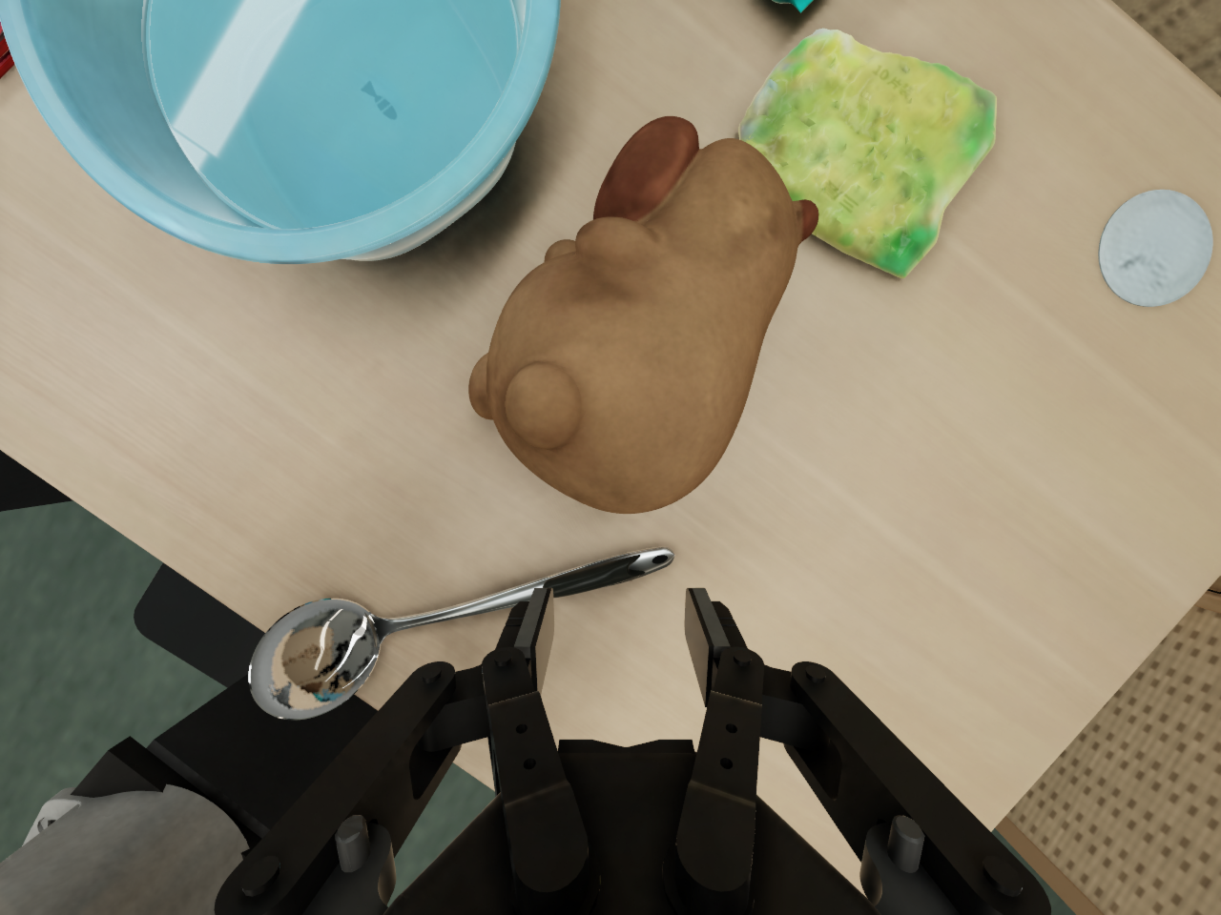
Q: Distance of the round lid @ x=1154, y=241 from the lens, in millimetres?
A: 293
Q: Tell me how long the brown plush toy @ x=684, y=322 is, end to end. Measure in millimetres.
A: 186
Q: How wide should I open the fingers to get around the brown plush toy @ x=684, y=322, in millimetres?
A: 111
